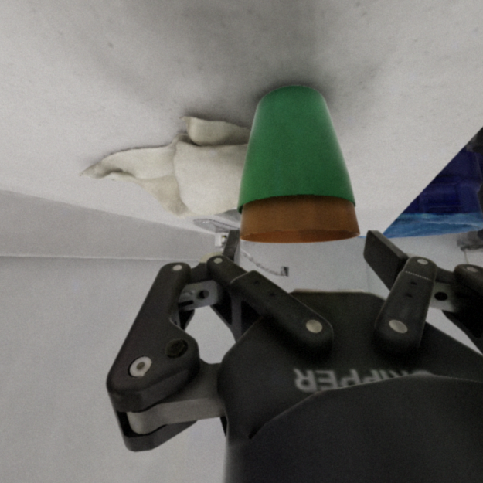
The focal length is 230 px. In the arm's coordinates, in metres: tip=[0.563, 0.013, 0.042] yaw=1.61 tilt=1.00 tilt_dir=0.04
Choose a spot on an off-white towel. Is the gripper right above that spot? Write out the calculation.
Off-white towel: pixel (205, 181)
Going straight down, the gripper lands at: (295, 145)
Offset right in the picture ≈ -0.081 m
Offset up in the picture ≈ -0.041 m
Picture right, in the arm's axes = (cos(yaw), sin(yaw)) = (cos(1.61), sin(1.61)) = (-0.039, 0.999)
Picture up, in the arm's axes = (-sin(yaw), cos(yaw)) = (-0.999, -0.039)
Move = offset right × picture right + offset up × picture up = -0.081 × (-0.039, 0.999) + (-0.041) × (-0.999, -0.039) = (0.044, -0.079) m
Goal = tip + move = (0.563, 0.013) + (0.044, -0.079) = (0.607, -0.066) m
Distance to move = √(0.044² + (-0.079)²) = 0.090 m
Lined up (within 0.02 m)? 0.090 ≥ 0.02, so no
